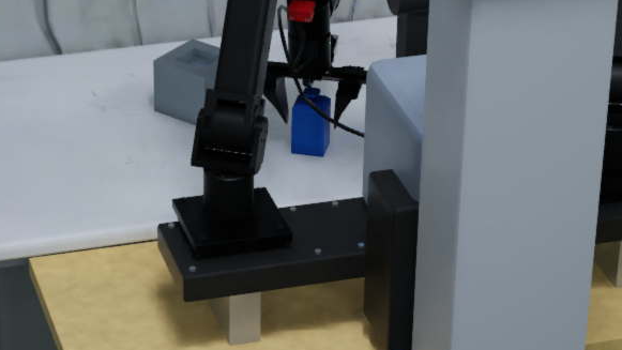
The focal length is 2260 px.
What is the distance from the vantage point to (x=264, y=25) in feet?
8.889

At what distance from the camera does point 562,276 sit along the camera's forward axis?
99.85 inches

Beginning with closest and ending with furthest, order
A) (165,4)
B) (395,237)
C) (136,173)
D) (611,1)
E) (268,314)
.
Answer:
(611,1) → (395,237) → (268,314) → (136,173) → (165,4)

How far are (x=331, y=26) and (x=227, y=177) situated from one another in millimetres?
829

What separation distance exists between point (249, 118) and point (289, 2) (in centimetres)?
35.1

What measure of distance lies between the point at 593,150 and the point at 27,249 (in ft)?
2.678

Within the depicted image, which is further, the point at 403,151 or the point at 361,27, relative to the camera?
the point at 361,27

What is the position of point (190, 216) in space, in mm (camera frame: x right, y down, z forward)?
(-147, 51, 2746)

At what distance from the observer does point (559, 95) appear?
95.25 inches

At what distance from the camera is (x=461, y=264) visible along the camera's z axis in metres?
2.488

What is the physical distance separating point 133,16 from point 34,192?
0.481 m

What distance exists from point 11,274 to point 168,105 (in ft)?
1.641

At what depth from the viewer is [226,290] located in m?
2.691

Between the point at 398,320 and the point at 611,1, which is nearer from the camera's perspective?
the point at 611,1

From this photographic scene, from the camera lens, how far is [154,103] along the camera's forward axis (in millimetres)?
3227

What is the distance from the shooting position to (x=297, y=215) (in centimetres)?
280.0

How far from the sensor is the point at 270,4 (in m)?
2.717

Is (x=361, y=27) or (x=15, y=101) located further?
(x=361, y=27)

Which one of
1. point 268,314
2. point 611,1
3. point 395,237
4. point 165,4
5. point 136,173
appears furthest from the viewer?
point 165,4

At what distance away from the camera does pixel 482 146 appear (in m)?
2.421

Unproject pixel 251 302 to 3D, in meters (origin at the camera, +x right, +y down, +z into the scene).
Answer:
(-0.072, 0.153, 2.728)

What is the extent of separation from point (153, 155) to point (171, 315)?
14.58 inches

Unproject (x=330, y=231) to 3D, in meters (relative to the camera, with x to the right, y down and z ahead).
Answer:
(0.024, 0.069, 2.767)
